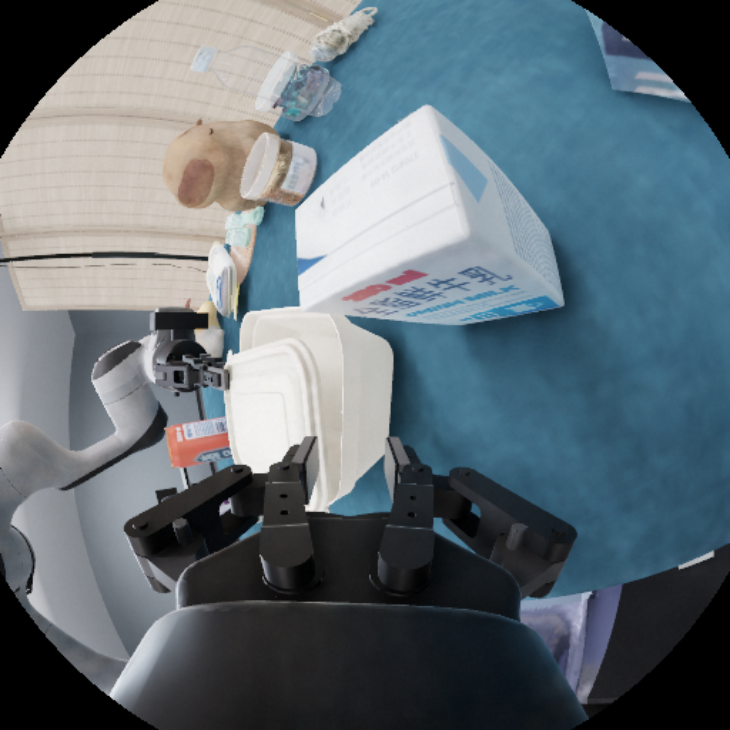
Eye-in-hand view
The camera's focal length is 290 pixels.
How far off is the clear plastic bottle @ (275, 84) from whoever took this picture? It's about 19.3 cm away.
Which one is closer up, the green brush @ (255, 216) or the brown jar @ (300, 161)? The brown jar is nearer the lens.
Tell me the distance from the viewpoint to the spot at pixel (418, 509). Somewhere near 7.4 cm.
Tell me the distance between the camera and the spot at pixel (233, 137). It's 27.0 cm away.
Say the depth of the spot at pixel (116, 204). About 66.3 cm.
Please identify which of the spot at pixel (203, 267) and the spot at pixel (254, 368) is nearest the camera. the spot at pixel (254, 368)
Out of the spot at pixel (315, 234) and the spot at pixel (355, 424), which is closer in? The closer one is the spot at pixel (315, 234).
How far is the spot at pixel (233, 137) located from the spot at pixel (116, 204)? Roughly 88.9 cm in a straight line.
